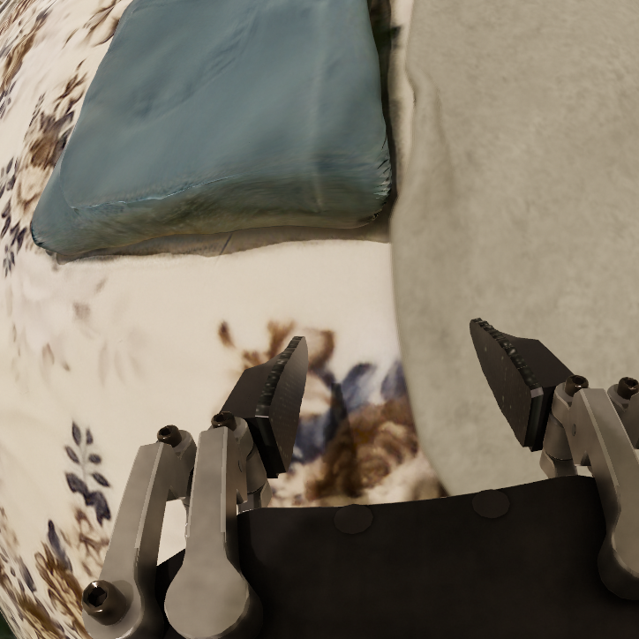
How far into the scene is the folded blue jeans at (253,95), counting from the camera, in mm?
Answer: Its depth is about 131 mm.
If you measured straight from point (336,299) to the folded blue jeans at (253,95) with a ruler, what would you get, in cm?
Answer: Approximately 10.6 cm.
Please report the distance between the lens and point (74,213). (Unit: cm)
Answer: That's 18.2 cm.
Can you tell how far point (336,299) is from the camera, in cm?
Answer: Approximately 17.7 cm.
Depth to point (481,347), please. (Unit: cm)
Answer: It's about 10.8 cm away.
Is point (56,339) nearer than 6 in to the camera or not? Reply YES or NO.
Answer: NO
